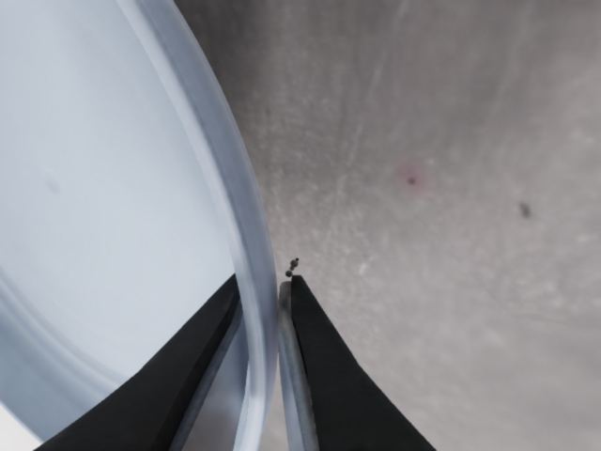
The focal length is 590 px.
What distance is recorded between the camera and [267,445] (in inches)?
12.52

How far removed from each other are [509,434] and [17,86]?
0.20 meters

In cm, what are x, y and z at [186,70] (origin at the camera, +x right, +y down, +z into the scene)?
(-1.8, -2.4, 9.1)

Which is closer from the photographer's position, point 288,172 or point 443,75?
point 443,75

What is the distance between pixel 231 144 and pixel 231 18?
125 millimetres

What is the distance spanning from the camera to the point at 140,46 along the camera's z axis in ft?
0.41

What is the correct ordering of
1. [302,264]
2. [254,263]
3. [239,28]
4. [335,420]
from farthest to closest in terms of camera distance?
[302,264], [239,28], [254,263], [335,420]

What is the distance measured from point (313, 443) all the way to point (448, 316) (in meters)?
0.15

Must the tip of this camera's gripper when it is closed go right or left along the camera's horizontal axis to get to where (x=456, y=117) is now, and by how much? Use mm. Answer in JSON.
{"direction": "right", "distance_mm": 54}

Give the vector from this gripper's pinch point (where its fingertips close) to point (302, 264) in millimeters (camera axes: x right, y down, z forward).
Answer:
(8, 1, 116)

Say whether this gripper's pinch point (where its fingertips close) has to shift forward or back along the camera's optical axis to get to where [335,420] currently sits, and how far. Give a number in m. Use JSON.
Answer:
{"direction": "back", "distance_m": 0.049}

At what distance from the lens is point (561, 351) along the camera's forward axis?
19.0cm

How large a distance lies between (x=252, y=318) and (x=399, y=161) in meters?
0.11

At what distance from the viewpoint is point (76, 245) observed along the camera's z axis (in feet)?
0.59

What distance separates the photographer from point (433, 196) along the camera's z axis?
0.19 meters

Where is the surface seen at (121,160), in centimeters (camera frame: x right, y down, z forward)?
(-4.5, -1.6, 14.7)

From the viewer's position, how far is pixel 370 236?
21.5cm

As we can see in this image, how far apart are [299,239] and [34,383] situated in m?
0.11

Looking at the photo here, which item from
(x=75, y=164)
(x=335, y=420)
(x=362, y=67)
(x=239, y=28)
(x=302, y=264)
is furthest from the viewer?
(x=302, y=264)

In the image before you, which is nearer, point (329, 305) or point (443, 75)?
point (443, 75)

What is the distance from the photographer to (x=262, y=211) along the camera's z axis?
4.33 inches

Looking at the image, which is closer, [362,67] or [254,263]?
[254,263]

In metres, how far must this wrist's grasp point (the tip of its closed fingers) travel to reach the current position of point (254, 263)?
0.03

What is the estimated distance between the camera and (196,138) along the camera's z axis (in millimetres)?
90

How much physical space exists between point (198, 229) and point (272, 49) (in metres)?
0.09

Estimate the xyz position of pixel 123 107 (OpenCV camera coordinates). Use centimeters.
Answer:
(-4.1, -2.8, 13.7)

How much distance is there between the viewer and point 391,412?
77 millimetres
